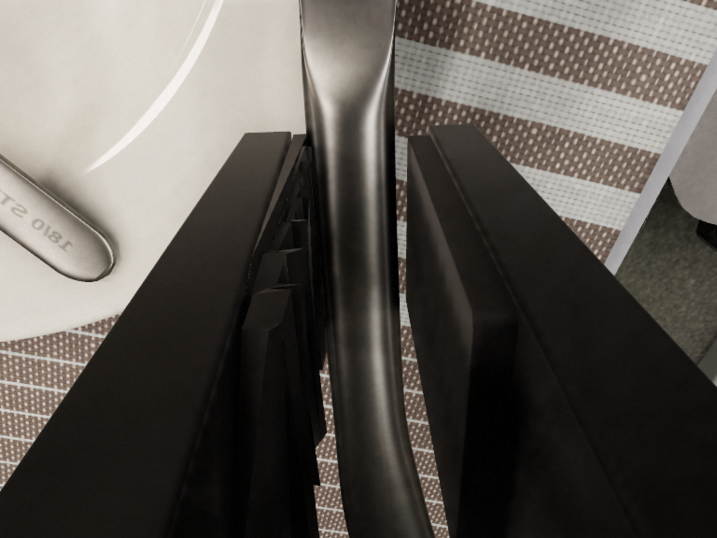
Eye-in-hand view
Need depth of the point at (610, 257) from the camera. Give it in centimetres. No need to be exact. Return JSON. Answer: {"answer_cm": 16}
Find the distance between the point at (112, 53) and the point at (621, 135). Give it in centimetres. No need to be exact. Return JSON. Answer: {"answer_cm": 12}
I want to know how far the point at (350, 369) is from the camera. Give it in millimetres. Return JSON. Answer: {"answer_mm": 89}
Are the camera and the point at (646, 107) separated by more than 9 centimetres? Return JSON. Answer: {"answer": true}
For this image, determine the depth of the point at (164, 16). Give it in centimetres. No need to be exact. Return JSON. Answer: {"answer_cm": 11}
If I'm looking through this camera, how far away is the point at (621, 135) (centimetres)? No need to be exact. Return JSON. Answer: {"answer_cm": 14}
